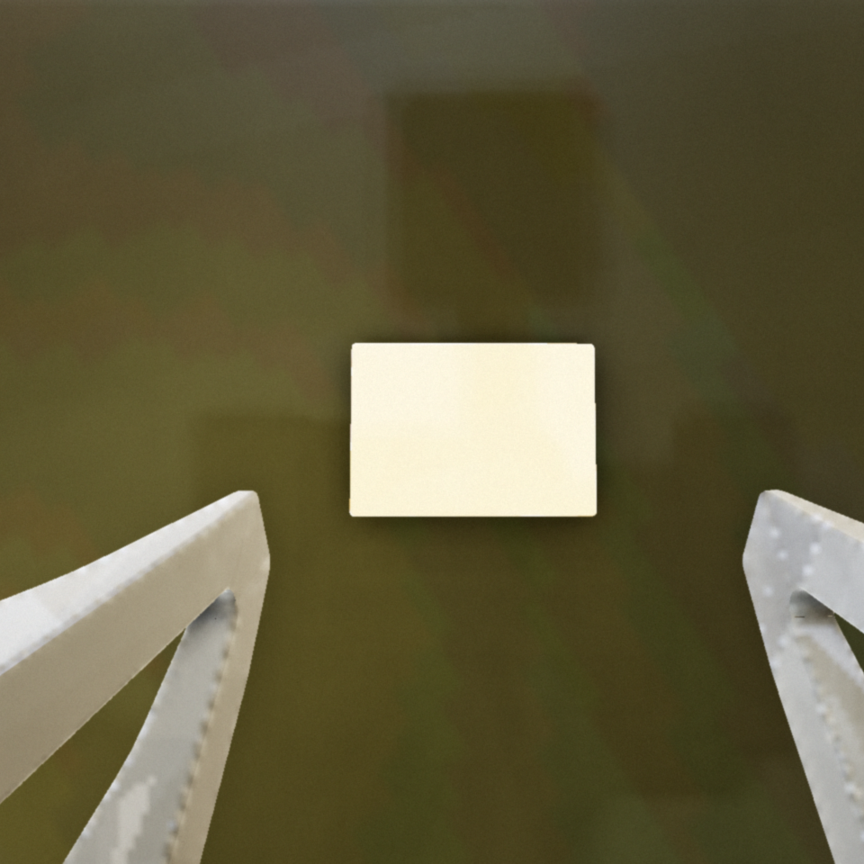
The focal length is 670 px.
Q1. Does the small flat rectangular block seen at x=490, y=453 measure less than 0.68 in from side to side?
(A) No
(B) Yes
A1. (A)

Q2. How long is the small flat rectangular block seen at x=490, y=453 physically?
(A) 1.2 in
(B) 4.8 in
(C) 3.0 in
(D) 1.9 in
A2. (D)

